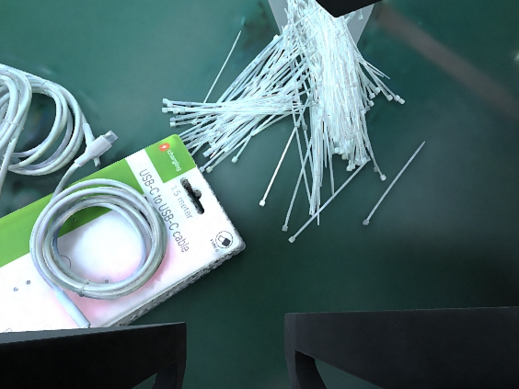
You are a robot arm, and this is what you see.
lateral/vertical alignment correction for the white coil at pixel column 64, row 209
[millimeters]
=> Left by 113mm; up by 47mm
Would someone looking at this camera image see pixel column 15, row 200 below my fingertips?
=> No
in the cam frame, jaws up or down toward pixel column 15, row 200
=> Up
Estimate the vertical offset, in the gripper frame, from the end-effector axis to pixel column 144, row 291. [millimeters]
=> Down by 12mm
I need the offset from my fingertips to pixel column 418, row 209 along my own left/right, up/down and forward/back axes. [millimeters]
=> Right by 171mm; up by 48mm; forward by 147mm
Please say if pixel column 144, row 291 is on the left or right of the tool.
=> Left
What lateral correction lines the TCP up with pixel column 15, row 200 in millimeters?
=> Left by 175mm
